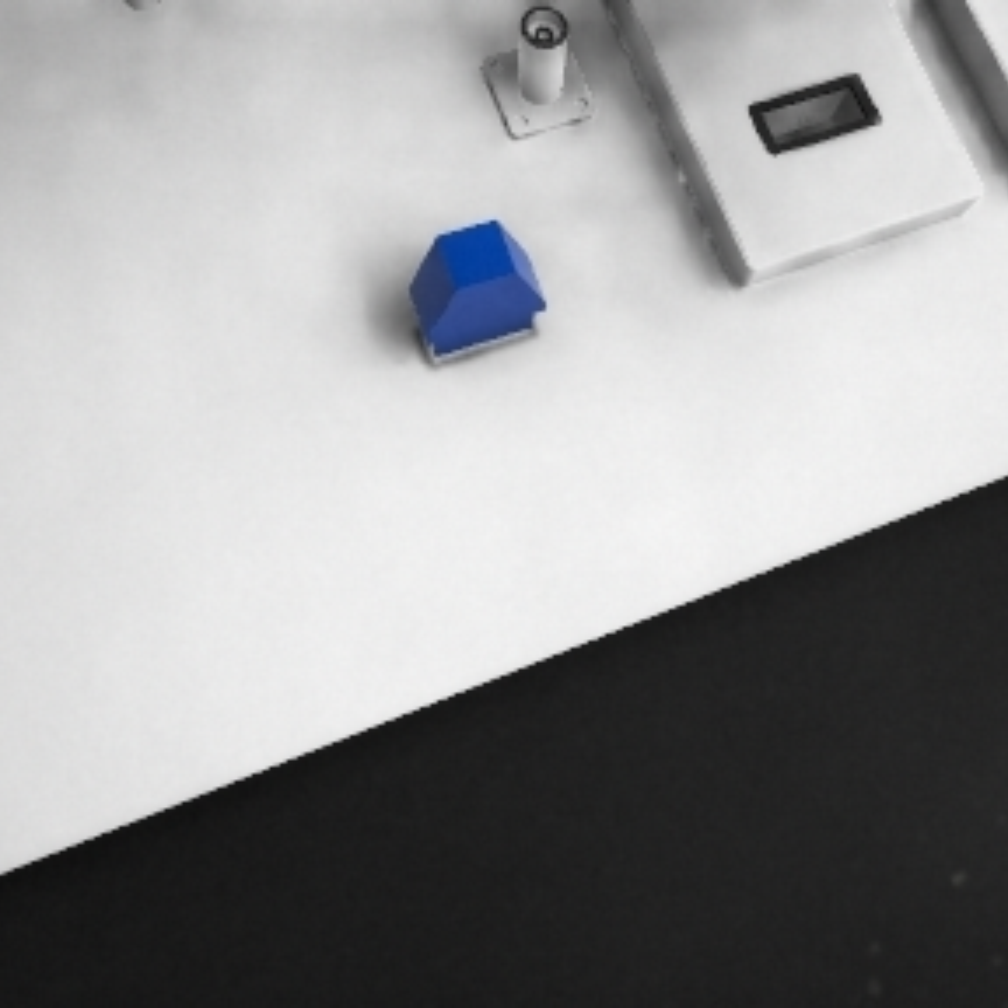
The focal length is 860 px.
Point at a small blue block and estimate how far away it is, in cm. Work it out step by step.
Position in the image: (470, 295)
Edge pixels: (413, 305), (531, 266)
Size in the image = sqrt((531 - 413)^2 + (305 - 266)^2) = 124 px
Physical size: about 2.0 cm
Depth = focal length * physical size / size in the image = 860 * 2.0 / 124 = 13.9 cm
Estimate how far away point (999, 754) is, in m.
0.153
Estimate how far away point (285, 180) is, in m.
0.156
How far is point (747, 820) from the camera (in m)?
0.146
